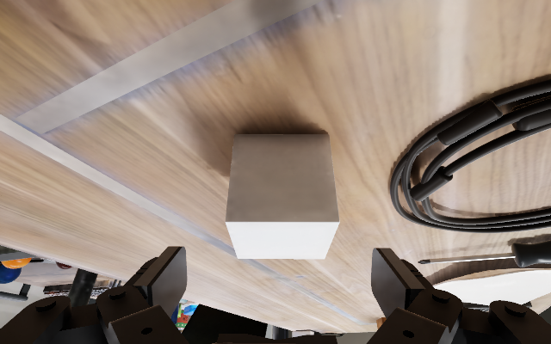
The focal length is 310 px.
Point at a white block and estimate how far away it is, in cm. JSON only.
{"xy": [296, 184], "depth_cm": 18.4}
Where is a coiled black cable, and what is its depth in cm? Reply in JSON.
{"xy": [436, 177], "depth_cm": 21.7}
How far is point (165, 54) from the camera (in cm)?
15.6
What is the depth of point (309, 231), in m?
0.182
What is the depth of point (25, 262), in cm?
71.6
